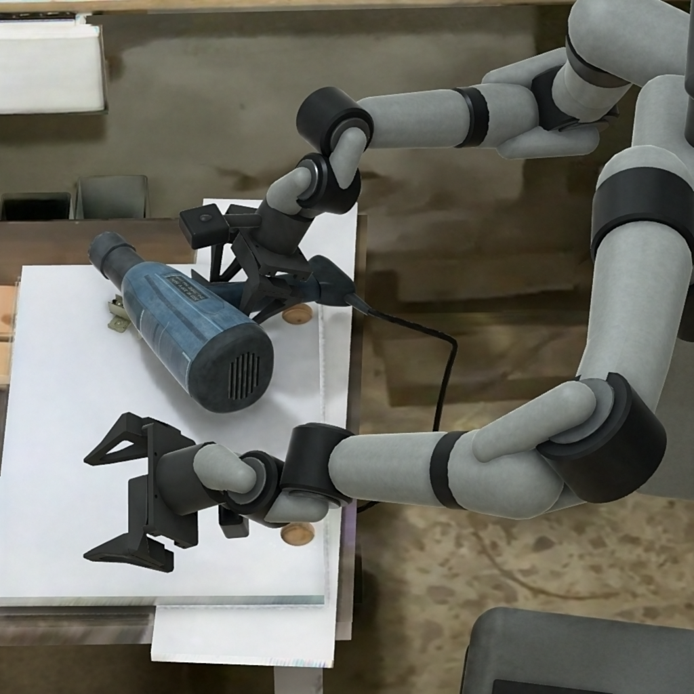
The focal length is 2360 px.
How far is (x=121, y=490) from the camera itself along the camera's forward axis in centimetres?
244.3

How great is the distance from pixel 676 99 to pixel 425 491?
493 mm

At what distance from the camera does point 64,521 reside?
2413 millimetres

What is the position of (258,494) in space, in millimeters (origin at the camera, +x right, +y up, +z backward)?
(-75, -126, -2014)

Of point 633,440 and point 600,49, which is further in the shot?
point 600,49

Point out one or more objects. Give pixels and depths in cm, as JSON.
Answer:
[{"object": "black power cord", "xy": [411, 324], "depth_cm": 254.0}, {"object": "large white board", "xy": [296, 636], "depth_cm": 232.8}]

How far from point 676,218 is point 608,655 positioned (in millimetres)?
1124

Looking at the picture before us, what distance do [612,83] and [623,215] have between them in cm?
42.4

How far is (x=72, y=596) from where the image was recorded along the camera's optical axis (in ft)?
7.692

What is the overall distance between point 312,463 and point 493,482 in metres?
0.206

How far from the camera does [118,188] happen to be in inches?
133.18

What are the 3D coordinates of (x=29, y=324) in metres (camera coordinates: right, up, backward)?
(-0.351, 0.024, -2.615)

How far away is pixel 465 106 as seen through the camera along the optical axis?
2473 millimetres

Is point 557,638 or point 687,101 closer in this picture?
point 687,101

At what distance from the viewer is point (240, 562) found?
2.375 meters

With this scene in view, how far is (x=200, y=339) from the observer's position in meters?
2.404

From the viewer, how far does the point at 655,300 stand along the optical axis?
1879mm

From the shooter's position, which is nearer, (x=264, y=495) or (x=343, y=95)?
(x=264, y=495)
